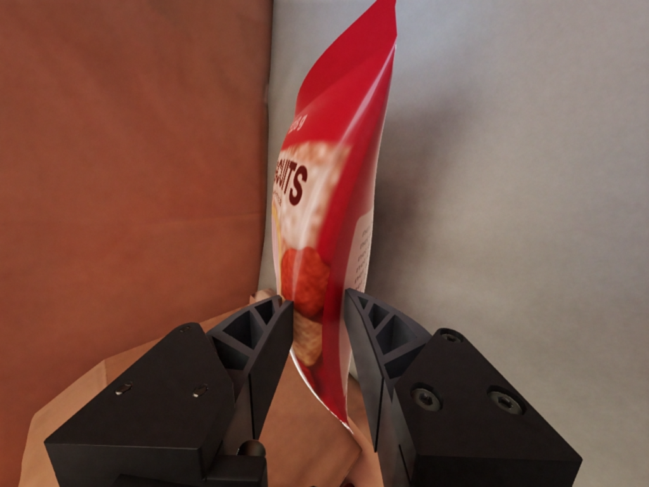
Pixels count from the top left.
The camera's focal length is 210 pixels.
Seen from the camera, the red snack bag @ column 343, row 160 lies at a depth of 8.4 centimeters.
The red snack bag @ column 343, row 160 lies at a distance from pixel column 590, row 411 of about 17.6 centimeters.
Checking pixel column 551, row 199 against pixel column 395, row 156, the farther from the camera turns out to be pixel column 395, row 156.
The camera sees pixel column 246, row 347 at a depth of 6.3 centimeters.
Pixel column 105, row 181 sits 18.2 centimeters from the camera.
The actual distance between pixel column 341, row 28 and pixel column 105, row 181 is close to 23.8 centimeters.
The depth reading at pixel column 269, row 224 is 28.8 centimeters.
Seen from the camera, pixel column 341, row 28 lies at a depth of 16.9 centimeters.
